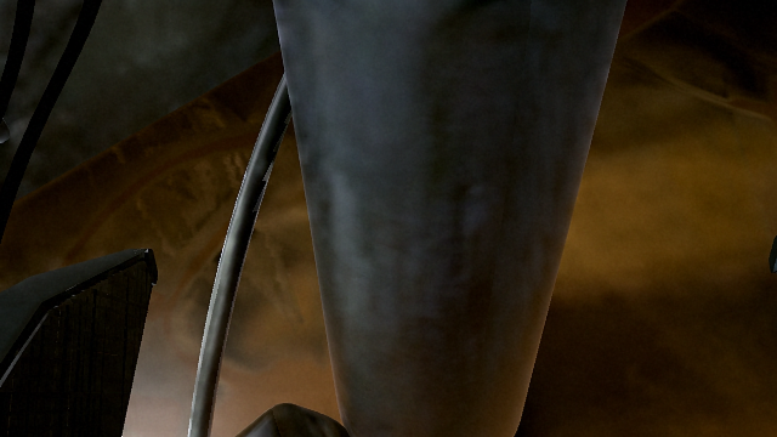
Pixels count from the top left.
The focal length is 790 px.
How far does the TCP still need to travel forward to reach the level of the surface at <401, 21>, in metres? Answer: Approximately 0.018 metres.
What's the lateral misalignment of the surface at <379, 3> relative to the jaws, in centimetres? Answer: Best guess: 1.3 centimetres to the left.
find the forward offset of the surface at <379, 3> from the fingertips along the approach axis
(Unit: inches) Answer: Something like 0.7 inches.
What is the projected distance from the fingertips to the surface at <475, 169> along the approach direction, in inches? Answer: Approximately 1.1 inches.
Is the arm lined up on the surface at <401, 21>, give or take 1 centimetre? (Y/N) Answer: N.
